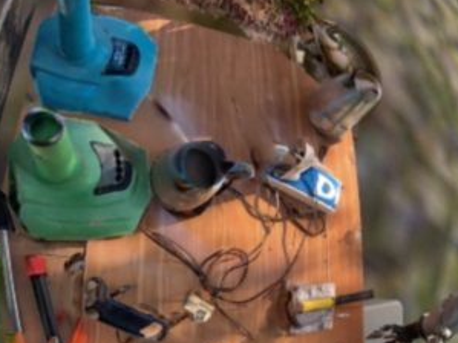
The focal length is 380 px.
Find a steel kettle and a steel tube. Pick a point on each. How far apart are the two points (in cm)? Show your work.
Steel kettle: at (187, 187), depth ≈ 82.7 cm
Steel tube: at (14, 340), depth ≈ 71.9 cm
Gap in the image plane ≈ 54.6 cm
Depth gap = 82.7 - 71.9 = 10.8 cm
Total distance = √(gap in the image plane² + depth gap²) = √(54.6² + 10.8²) = 55.7 cm
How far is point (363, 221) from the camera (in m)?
1.754
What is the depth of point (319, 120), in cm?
118.1
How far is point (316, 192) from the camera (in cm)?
105.5
